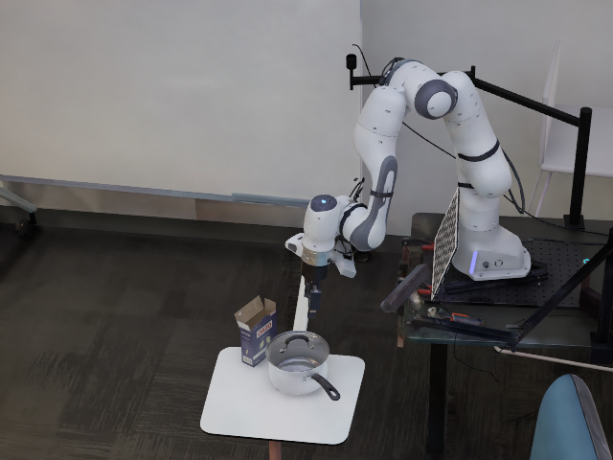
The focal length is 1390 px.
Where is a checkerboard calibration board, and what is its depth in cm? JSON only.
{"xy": [445, 236], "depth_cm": 395.9}
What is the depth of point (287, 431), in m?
3.70
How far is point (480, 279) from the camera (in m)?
3.90
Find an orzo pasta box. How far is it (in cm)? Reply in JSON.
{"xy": [252, 323], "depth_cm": 390.9}
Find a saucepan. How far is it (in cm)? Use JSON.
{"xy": [288, 383], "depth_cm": 378.2}
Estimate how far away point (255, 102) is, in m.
4.66
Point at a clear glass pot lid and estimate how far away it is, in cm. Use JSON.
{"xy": [292, 353], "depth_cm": 378.9}
